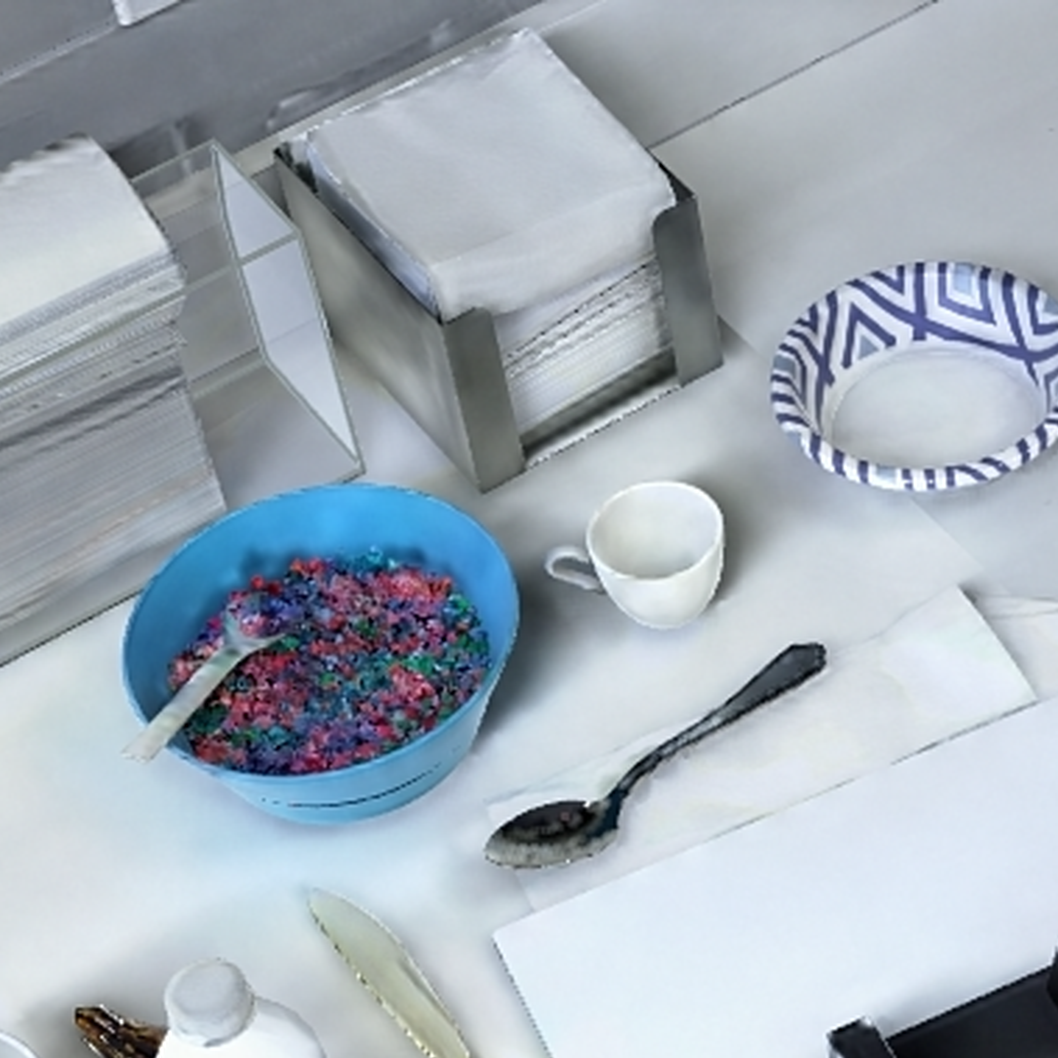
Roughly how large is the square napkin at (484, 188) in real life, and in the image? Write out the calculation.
Physical size ≈ 12.8 cm
Edges: (382, 236), (622, 124)
Size in pixels = √((622 − 382)² + (236 − 124)²) = 265 px
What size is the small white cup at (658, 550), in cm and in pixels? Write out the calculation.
Physical size ≈ 6.5 cm
Edges: (591, 514), (716, 581)
Size in pixels = √((716 − 591)² + (581 − 514)²) = 142 px
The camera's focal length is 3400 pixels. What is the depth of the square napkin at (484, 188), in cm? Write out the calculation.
Distance = focal length × physical size ÷ size in pixels = 3400 × 12.8 ÷ 265 = 164.2 cm
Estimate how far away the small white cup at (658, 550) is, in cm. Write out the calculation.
Distance = focal length × physical size ÷ size in pixels = 3400 × 6.5 ÷ 142 = 155.6 cm
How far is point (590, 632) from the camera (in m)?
1.565
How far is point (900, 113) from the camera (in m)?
1.788
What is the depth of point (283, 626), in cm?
153.0
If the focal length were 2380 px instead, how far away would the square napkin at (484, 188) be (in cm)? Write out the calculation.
Distance = focal length × physical size ÷ size in pixels = 2380 × 12.8 ÷ 265 = 115.0 cm
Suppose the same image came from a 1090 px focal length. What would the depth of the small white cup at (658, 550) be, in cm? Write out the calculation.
Distance = focal length × physical size ÷ size in pixels = 1090 × 6.5 ÷ 142 = 49.9 cm
